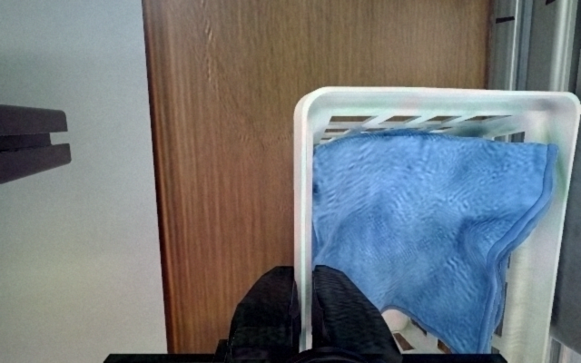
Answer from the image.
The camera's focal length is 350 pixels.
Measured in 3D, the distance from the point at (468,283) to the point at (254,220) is 3.9 inches.
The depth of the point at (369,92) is 4.0 inches.
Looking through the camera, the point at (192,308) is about 6.6 inches away.
